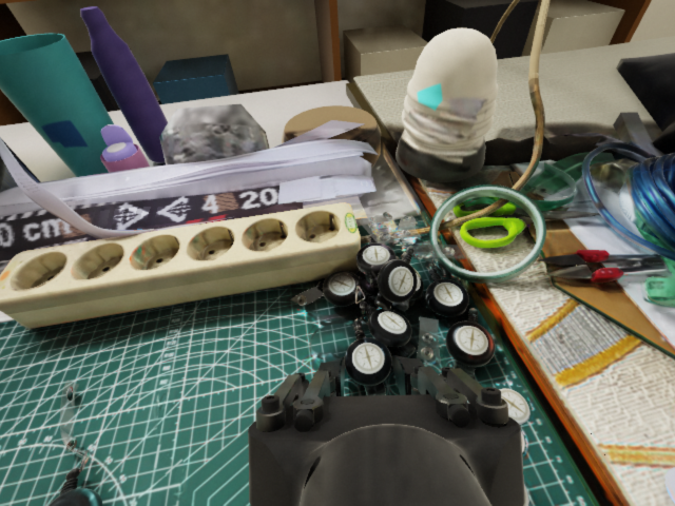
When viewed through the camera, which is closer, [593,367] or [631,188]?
[593,367]

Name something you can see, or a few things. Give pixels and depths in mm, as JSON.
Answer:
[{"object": "cream power strip", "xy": [168, 270], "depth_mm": 244}, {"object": "round black keychain", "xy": [364, 362], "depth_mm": 210}]

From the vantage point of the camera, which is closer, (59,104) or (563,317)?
(563,317)

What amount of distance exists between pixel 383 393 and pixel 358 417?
10.1 centimetres

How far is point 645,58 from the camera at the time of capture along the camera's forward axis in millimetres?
477

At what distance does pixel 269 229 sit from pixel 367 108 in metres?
0.29

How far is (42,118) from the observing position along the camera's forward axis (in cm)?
33.2

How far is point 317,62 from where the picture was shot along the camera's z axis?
1.29 meters

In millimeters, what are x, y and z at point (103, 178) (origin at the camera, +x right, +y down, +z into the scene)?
(-231, -74, 316)

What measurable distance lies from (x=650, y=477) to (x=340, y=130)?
0.36 m

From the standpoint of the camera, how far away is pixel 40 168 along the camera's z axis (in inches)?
17.86

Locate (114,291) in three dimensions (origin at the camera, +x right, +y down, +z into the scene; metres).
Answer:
(-0.173, 0.030, 0.248)

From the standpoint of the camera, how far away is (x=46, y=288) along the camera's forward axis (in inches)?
9.44

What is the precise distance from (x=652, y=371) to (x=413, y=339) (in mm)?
146

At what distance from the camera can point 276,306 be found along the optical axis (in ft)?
0.87

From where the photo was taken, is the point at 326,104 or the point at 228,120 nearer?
the point at 228,120

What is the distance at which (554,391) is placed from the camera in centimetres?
19.0

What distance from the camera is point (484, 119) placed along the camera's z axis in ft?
0.90
